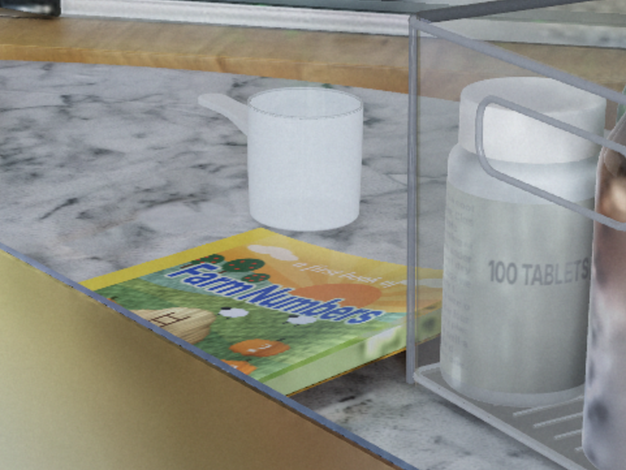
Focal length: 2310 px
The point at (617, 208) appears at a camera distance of 663 millimetres.
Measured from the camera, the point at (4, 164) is 1001 millimetres away.
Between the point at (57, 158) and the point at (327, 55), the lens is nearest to the point at (57, 158).
